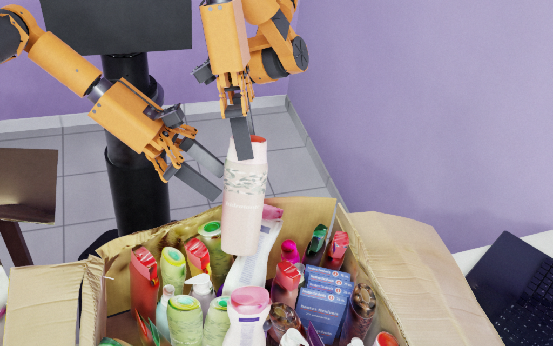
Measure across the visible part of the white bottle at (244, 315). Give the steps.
Actual span ≈ 5.7 cm
Edge pixels: (228, 314), (266, 318)
Span in pixels = √((266 − 228)² + (318 − 314)²) = 38 px
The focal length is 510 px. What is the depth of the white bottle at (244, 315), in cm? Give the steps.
Depth = focal length × actual span ÷ span in pixels = 510 × 5.7 ÷ 38 = 76.5 cm
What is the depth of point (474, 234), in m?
1.601
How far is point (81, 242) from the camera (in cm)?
230.0
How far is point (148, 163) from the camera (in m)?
1.289
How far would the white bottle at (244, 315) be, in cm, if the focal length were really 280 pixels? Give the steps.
Depth = focal length × actual span ÷ span in pixels = 280 × 5.7 ÷ 38 = 42.0 cm
